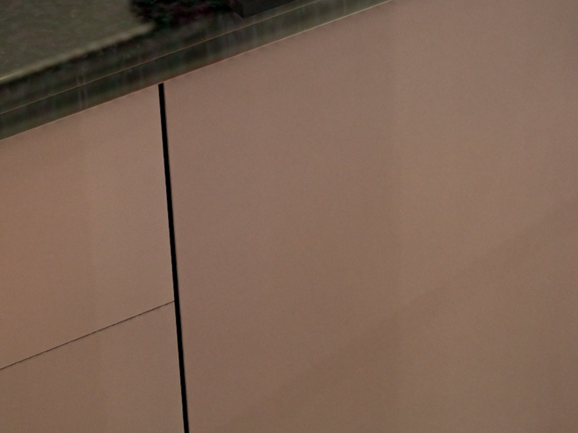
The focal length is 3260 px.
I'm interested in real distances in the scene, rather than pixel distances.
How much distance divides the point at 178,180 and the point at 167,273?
8.4 cm

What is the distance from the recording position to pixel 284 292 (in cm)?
260.2

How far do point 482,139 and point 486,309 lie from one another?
0.175 m

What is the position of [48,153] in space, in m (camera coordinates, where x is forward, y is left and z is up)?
(2.401, 0.177, 0.047)

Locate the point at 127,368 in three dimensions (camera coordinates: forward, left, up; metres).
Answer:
(2.552, 0.126, -0.119)

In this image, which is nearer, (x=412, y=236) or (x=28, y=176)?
(x=28, y=176)

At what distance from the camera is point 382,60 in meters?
2.534

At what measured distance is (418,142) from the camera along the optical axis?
8.525ft

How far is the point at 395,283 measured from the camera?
104.90 inches

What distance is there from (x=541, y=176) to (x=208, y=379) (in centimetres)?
33.0

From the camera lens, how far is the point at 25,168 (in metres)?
2.396

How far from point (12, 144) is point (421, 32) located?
35.7cm

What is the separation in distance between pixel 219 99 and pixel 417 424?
1.417ft

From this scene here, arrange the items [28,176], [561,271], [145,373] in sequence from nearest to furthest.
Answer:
[28,176] < [145,373] < [561,271]

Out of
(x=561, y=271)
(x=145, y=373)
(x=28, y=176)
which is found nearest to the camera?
(x=28, y=176)

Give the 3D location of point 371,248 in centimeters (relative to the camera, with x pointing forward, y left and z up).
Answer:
(263.0, -6.7, -2.6)

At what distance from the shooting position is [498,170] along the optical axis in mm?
2663

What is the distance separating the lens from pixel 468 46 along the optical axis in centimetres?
257.5

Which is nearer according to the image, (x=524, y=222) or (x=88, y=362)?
(x=88, y=362)

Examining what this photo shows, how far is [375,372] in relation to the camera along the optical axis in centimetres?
270.4

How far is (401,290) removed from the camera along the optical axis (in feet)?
8.767

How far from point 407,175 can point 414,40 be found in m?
0.126

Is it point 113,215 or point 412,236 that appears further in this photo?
point 412,236
